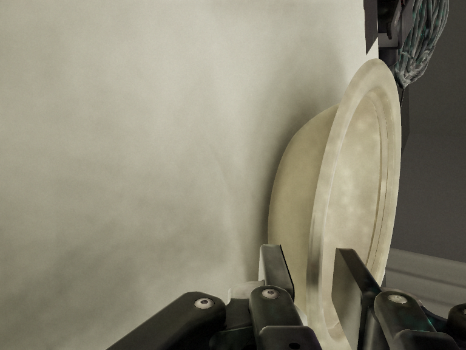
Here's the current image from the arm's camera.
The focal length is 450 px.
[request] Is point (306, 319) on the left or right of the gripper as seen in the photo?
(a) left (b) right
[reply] (b)
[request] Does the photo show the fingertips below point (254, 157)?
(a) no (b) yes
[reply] (b)
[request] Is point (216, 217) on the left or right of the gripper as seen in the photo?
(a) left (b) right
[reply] (a)
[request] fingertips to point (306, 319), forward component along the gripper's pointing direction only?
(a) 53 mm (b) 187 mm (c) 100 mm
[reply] (c)
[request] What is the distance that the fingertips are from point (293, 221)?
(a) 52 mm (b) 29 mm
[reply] (b)
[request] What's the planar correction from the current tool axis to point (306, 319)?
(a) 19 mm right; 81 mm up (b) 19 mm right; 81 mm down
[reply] (b)
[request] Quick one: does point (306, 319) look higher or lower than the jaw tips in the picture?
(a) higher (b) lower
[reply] (b)
